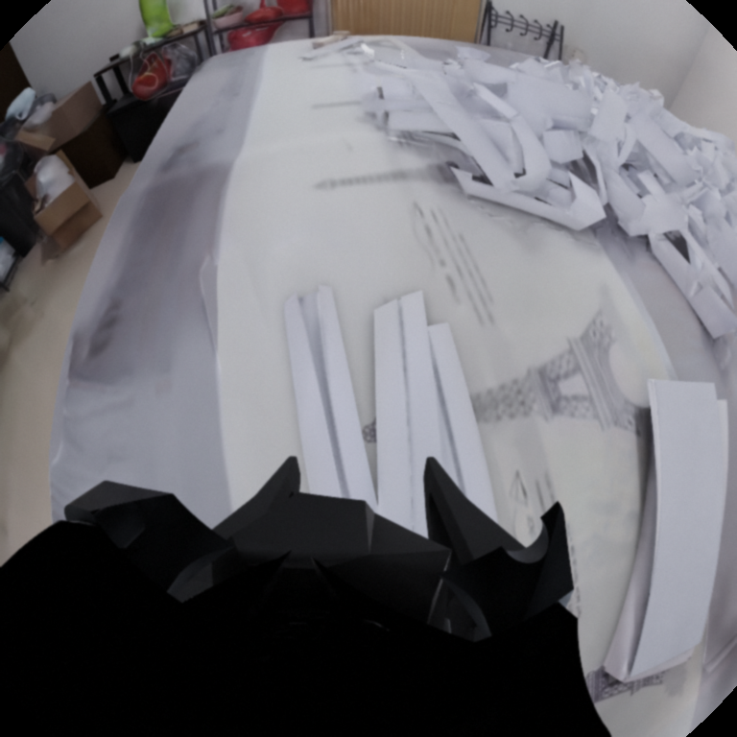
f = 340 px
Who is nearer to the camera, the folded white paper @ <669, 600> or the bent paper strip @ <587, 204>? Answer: The folded white paper.
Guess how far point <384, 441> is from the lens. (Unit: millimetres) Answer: About 241 millimetres.
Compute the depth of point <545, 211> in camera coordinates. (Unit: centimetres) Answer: About 33.6 centimetres.
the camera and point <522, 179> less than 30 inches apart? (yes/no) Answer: Yes.
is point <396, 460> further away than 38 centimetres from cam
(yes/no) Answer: No.
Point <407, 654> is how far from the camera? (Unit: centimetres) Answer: About 1.4 centimetres.
